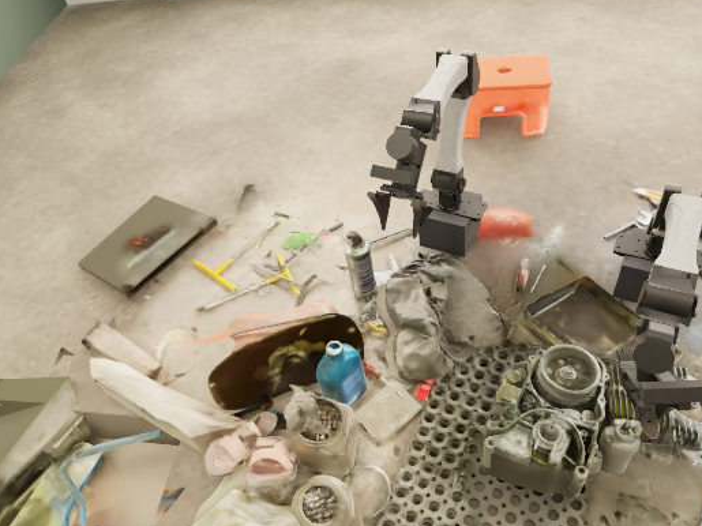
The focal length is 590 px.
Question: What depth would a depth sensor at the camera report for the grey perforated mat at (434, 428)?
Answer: 1.40 m

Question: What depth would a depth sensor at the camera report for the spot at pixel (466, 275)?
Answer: 1.65 m

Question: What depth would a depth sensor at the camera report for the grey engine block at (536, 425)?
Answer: 1.13 m

